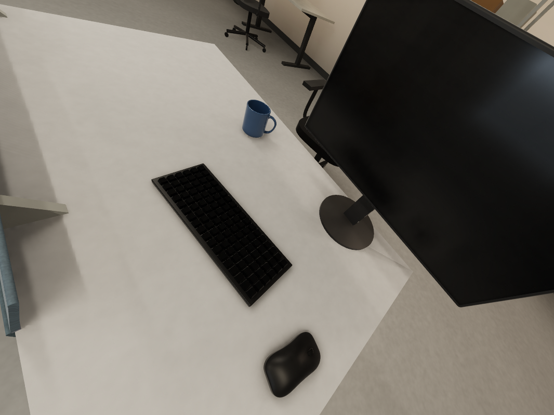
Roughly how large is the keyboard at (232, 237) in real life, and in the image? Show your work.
Real size: about 35.5 cm
Edges: (180, 170), (270, 286)
Size in pixels = sqrt((270 - 180)^2 + (286 - 170)^2) = 147 px
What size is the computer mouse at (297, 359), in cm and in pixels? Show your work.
Real size: about 10.7 cm
Edges: (267, 382), (317, 346)
Size in pixels = sqrt((317 - 267)^2 + (382 - 346)^2) = 62 px
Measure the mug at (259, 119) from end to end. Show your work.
Real size: about 10.7 cm
Edges: (244, 116), (276, 123)
Size in pixels = sqrt((276 - 244)^2 + (123 - 116)^2) = 33 px
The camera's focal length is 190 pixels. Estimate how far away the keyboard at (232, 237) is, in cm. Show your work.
Distance from the camera = focal length * real size / size in pixels = 190 * 35.5 / 147 = 45.9 cm
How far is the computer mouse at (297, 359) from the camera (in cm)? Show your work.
Distance from the camera = focal length * real size / size in pixels = 190 * 10.7 / 62 = 32.8 cm
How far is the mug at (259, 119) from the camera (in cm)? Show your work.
Distance from the camera = focal length * real size / size in pixels = 190 * 10.7 / 33 = 61.6 cm
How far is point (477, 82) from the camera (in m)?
0.301
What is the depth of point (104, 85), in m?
0.559
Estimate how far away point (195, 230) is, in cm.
41.6
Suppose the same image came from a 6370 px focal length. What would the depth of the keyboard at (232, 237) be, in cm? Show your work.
Distance from the camera = focal length * real size / size in pixels = 6370 * 35.5 / 147 = 1538.3 cm
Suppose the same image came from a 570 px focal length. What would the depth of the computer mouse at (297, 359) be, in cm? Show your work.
Distance from the camera = focal length * real size / size in pixels = 570 * 10.7 / 62 = 98.4 cm
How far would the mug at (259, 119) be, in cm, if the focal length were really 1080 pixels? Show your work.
Distance from the camera = focal length * real size / size in pixels = 1080 * 10.7 / 33 = 350.2 cm
